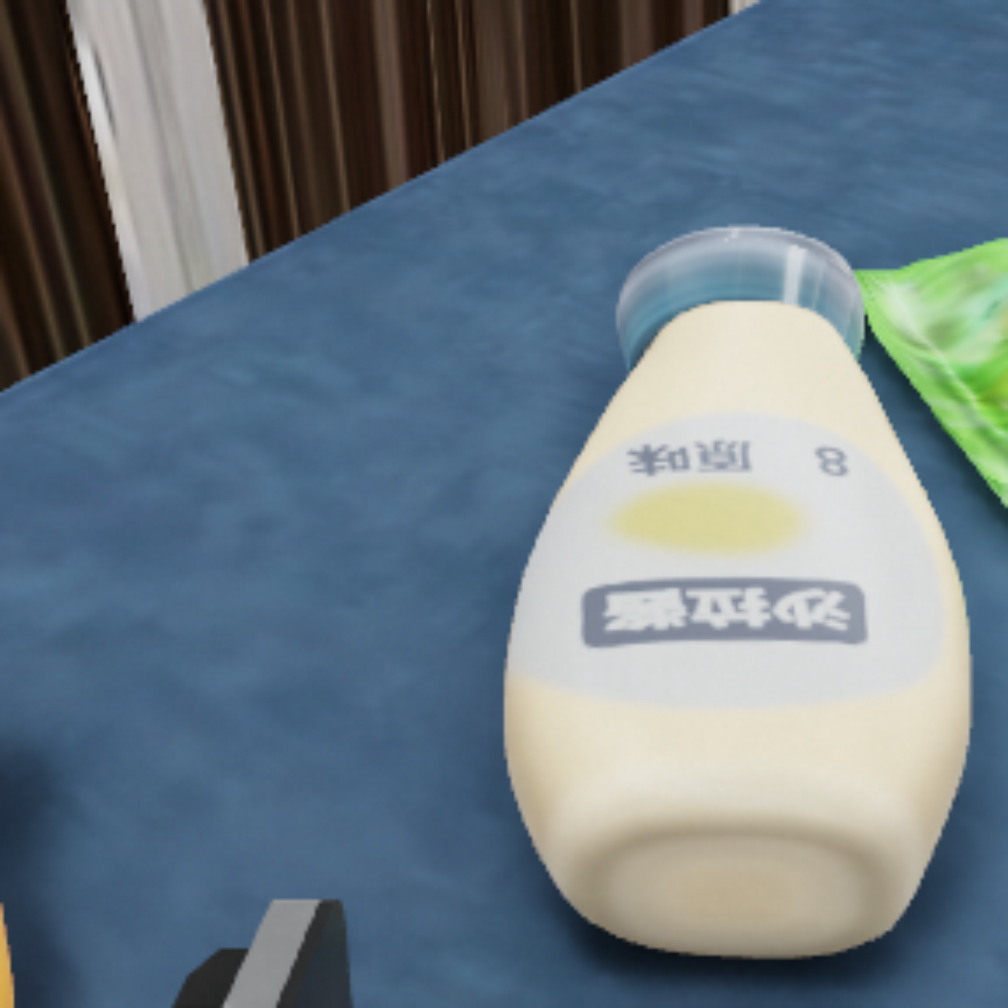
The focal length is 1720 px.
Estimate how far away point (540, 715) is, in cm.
25.2
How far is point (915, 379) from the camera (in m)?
0.374
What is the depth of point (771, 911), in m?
0.243
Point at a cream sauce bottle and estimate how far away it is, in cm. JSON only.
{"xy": [785, 817], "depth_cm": 23.5}
